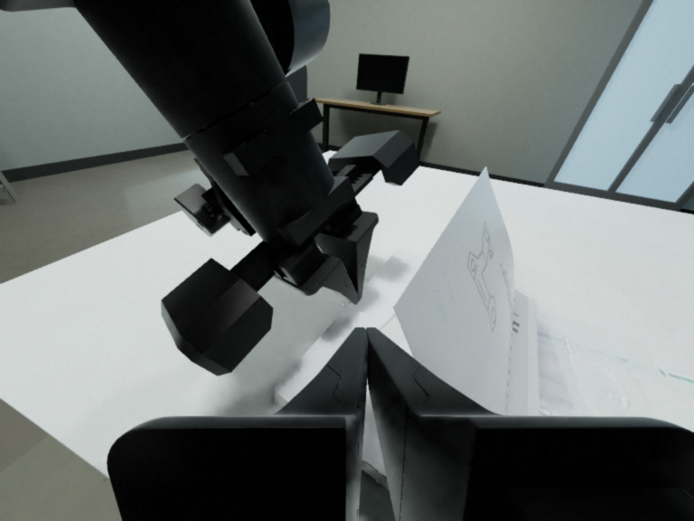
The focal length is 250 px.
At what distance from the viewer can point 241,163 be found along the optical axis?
10.1 centimetres

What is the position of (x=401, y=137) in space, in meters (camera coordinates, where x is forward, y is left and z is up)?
(0.172, -0.037, 0.084)

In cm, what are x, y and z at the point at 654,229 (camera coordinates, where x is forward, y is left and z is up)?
(47.3, -57.9, 5.9)

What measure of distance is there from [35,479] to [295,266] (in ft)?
3.675

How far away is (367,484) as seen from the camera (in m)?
0.139

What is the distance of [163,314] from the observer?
13.2 centimetres

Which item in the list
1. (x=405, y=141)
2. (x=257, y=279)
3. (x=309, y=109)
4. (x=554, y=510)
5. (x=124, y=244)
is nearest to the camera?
(x=554, y=510)

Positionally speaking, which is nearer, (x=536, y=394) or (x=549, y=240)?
(x=536, y=394)

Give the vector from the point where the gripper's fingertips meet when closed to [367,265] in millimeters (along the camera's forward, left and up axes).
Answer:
(203, -18, 27)

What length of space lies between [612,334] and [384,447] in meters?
0.304

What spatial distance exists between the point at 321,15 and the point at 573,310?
347 mm

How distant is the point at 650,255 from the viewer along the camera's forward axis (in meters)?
0.385

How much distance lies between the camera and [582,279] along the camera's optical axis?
31.7 centimetres

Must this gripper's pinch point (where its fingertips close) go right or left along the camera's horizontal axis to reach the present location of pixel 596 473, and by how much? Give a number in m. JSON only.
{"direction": "right", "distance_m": 0.023}

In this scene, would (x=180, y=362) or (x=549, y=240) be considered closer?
(x=180, y=362)

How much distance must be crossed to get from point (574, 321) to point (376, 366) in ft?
0.940

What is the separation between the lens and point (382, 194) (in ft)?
1.672

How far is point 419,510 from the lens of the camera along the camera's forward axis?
4.7 cm

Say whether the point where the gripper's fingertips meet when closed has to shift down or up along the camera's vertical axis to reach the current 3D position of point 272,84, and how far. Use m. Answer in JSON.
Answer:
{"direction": "up", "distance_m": 0.105}

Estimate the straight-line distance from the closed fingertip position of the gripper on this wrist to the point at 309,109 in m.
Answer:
0.106

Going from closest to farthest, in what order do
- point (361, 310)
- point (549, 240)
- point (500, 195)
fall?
point (361, 310) < point (549, 240) < point (500, 195)

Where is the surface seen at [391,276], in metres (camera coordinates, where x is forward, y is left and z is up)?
(0.269, -0.048, -0.017)

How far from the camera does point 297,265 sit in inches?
5.56

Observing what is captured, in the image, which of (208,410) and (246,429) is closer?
(246,429)

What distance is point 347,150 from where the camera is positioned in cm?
18.7

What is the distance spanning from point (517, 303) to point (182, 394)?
29.3cm

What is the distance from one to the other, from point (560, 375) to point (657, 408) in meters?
0.063
